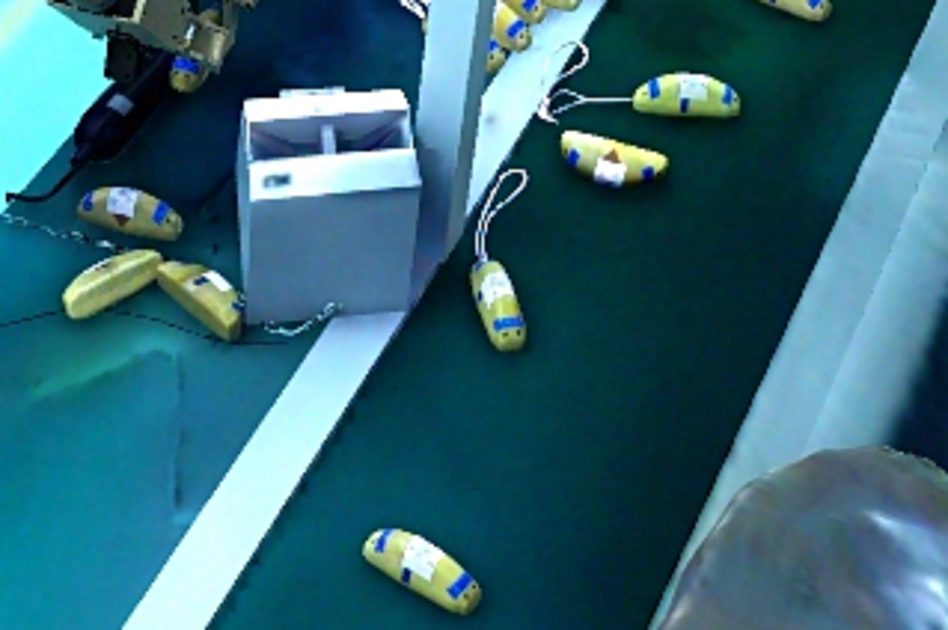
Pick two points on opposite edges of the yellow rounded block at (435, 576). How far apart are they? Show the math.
Actual size ≈ 9.0 cm
Edge pixels: (372, 535), (478, 605)
Size in pixels = √((478 − 372)² + (605 − 535)²) = 127 px
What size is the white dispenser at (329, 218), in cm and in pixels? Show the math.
Actual size ≈ 18.5 cm
Edge pixels: (322, 89), (336, 317)
Size in pixels = √((336 − 322)² + (317 − 89)²) = 228 px
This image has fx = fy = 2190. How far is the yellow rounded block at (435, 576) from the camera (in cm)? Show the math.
Depth = focal length × actual size / size in pixels = 2190 × 9.0 / 127 = 155.2 cm
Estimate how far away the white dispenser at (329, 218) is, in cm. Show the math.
Depth = focal length × actual size / size in pixels = 2190 × 18.5 / 228 = 177.7 cm
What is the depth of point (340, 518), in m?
1.635
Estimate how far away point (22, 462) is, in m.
1.675
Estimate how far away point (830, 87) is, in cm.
198.1
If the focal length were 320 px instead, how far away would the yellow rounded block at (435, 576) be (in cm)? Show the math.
Depth = focal length × actual size / size in pixels = 320 × 9.0 / 127 = 22.7 cm
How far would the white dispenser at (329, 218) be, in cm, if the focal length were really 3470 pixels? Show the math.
Depth = focal length × actual size / size in pixels = 3470 × 18.5 / 228 = 281.6 cm
